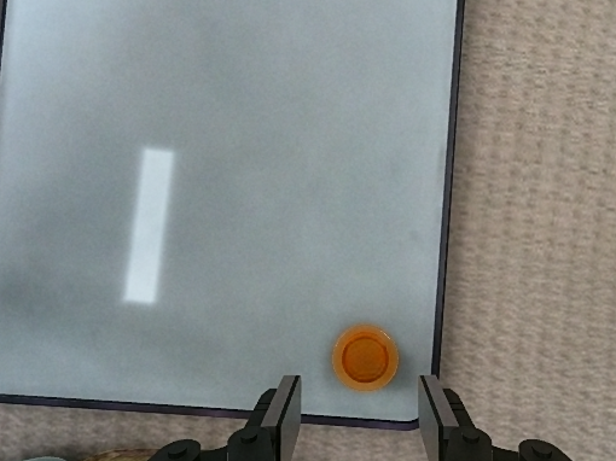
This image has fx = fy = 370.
Q: The small orange disc @ x=362, y=345 - up or down from the gripper axis in the wrist image? Tell me briefly.
A: Should be up.
Q: The small orange disc @ x=362, y=345 — how far ahead of the fingertips along the approach axis? [centimetres] Tell me briefly.
A: 1.8cm or so.
Q: What lateral correction lines the TCP up with pixel x=3, y=161? [centimetres] Tell me briefly.
A: 17.3cm left.
Q: Based on the hand-eye camera, up or down to aim at pixel x=3, y=161? Answer in a sentence.
A: I'd say up.
Q: What depth does the camera see pixel x=3, y=161 at? [centimetres] Tell me briefly.
A: Somewhere near 17.8cm.
